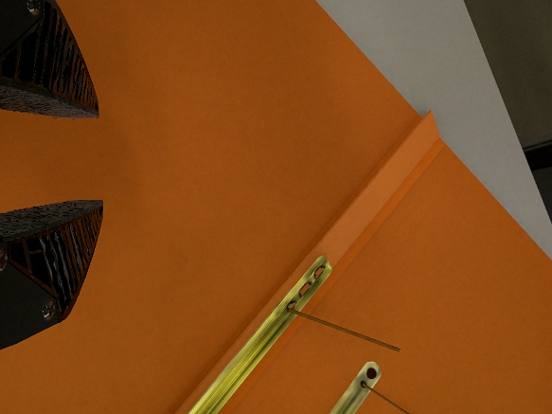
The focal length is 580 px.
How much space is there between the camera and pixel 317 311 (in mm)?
289

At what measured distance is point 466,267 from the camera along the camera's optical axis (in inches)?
12.61

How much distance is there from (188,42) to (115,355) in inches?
5.88

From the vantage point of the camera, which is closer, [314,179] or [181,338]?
[181,338]

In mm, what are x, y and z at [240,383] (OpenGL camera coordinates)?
(-16, -79, -265)

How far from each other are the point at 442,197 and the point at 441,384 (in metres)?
0.100

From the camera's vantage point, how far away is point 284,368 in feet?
0.919

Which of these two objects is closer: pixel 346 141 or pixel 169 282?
pixel 169 282

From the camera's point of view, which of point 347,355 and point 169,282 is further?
point 347,355

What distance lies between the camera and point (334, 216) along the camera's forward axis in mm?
298

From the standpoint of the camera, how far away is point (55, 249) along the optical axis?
6.09 inches

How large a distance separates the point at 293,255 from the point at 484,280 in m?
0.115

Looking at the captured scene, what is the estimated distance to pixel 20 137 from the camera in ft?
0.835

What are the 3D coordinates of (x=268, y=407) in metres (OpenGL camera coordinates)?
(-0.003, -0.094, -0.275)

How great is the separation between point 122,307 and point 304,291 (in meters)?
0.085

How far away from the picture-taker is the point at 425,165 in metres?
0.319

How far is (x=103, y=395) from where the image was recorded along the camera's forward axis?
9.96 inches
